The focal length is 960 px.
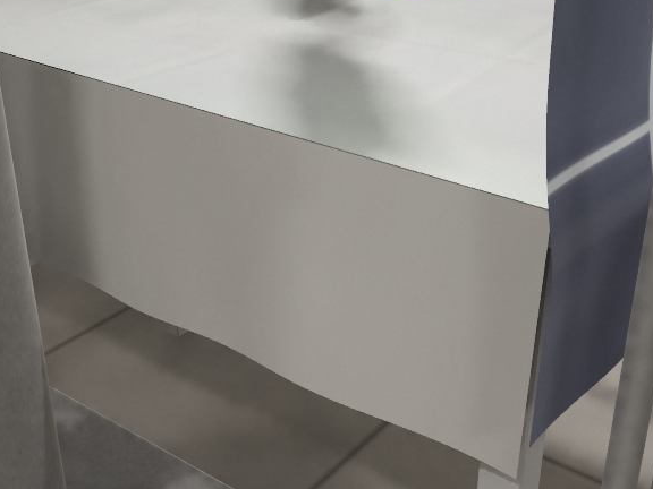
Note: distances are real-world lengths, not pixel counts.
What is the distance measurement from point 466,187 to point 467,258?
49 mm

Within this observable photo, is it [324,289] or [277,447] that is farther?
[277,447]

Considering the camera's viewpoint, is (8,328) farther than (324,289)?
Yes

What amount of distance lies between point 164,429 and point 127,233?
79.3cm

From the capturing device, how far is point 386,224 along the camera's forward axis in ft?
2.10

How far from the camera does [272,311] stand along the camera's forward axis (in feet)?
2.42

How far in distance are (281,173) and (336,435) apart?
0.92 meters

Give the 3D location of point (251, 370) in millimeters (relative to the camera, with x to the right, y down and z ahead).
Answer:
(-132, 222, 1683)

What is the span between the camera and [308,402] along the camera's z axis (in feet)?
5.26

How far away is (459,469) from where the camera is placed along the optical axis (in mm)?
1456

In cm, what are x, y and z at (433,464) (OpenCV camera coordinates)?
(16.4, 33.7, 146.5)

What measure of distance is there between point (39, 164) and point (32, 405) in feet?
0.71

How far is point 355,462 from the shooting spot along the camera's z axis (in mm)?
1470

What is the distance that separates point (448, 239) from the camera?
61.5 centimetres

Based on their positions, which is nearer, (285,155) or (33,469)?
(285,155)

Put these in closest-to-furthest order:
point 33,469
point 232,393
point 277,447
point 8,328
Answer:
1. point 8,328
2. point 33,469
3. point 277,447
4. point 232,393

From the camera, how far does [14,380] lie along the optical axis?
0.82m

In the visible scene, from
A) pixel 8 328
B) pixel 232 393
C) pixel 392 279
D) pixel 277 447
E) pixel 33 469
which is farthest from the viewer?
pixel 232 393

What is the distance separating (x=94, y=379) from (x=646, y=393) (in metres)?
1.33

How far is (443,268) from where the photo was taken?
24.63 inches

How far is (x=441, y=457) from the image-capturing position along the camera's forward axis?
1.48 m

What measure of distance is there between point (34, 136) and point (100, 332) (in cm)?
98.7

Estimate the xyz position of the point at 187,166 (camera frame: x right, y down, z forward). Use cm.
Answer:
(-10.8, -6.0, 74.4)
